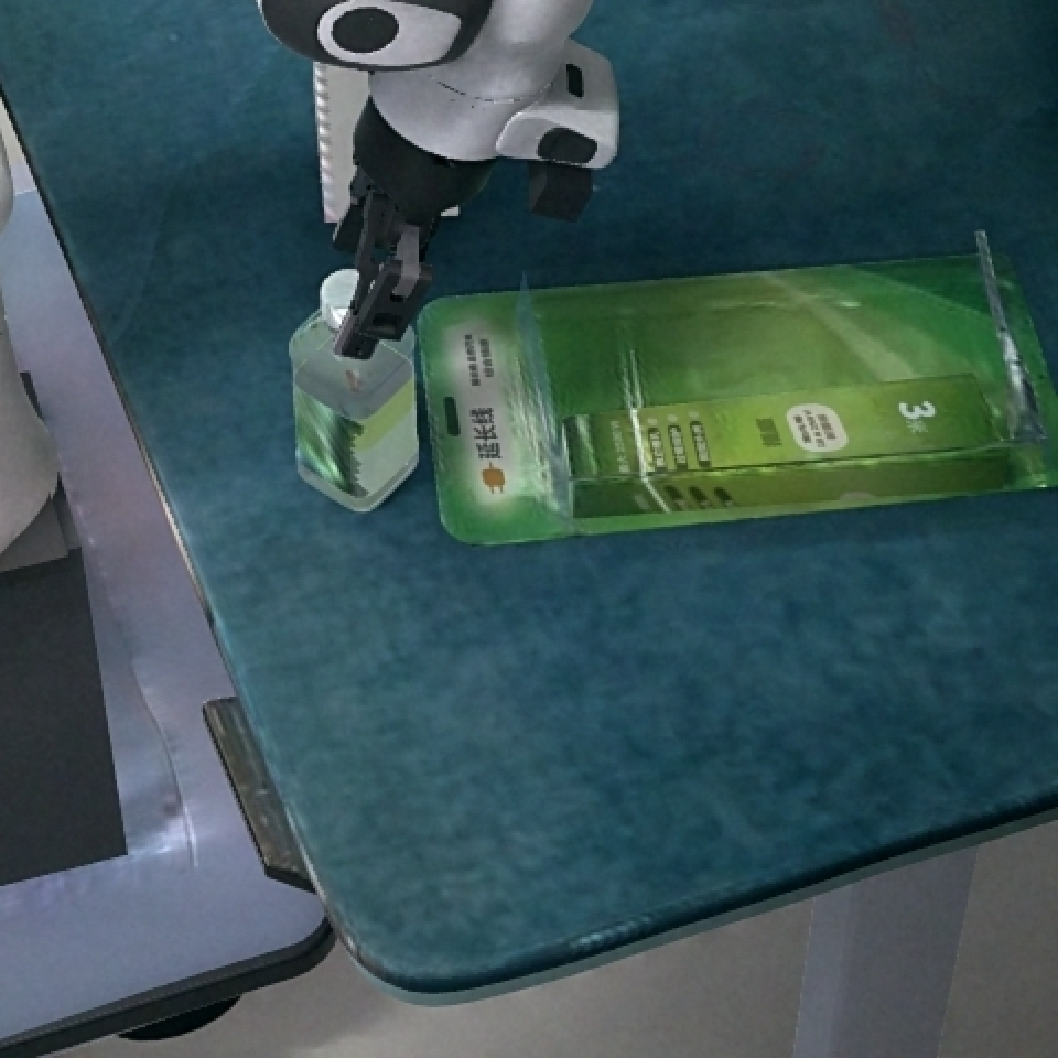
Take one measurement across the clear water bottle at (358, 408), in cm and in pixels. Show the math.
Physical size: about 6.9 cm
Opposite edges: (295, 411), (416, 406)
Size in the image = sqrt((416 - 295)^2 + (411 - 406)^2) = 121 px
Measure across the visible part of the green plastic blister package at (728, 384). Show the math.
Physical size: about 36.6 cm
Opposite edges: (427, 416), (1042, 352)
Size in the image = sqrt((1042 - 427)^2 + (416 - 352)^2) = 618 px
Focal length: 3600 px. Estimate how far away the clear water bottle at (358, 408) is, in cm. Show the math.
Distance = focal length * physical size / size in the image = 3600 * 6.9 / 121 = 205.3 cm
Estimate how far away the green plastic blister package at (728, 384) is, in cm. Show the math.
Distance = focal length * physical size / size in the image = 3600 * 36.6 / 618 = 213.2 cm
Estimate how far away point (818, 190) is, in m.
2.23
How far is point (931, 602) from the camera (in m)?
2.03
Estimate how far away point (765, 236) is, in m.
2.21
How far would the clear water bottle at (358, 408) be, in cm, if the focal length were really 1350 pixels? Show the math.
Distance = focal length * physical size / size in the image = 1350 * 6.9 / 121 = 77.0 cm
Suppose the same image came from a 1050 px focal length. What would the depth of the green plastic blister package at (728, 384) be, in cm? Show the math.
Distance = focal length * physical size / size in the image = 1050 * 36.6 / 618 = 62.2 cm
